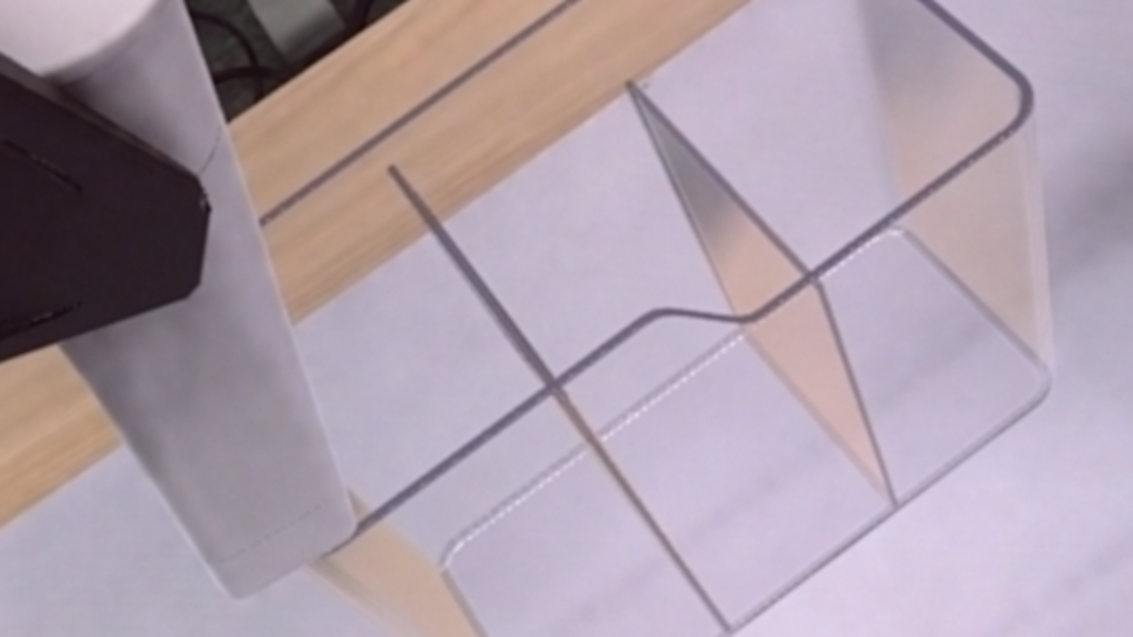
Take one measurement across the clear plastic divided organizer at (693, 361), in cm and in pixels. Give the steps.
Physical size ≈ 11.0 cm
Opposite edges: (472, 66), (839, 556)
Apparent size = √((839 - 472)² + (556 - 66)²) = 612 px
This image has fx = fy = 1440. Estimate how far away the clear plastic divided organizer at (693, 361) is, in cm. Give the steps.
Distance = focal length · physical size / apparent size = 1440 · 11.0 / 612 = 25.9 cm
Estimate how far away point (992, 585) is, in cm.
27.4
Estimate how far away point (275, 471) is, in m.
0.161
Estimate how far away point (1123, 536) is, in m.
0.271
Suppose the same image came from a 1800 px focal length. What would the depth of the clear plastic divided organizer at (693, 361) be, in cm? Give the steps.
Distance = focal length · physical size / apparent size = 1800 · 11.0 / 612 = 32.4 cm
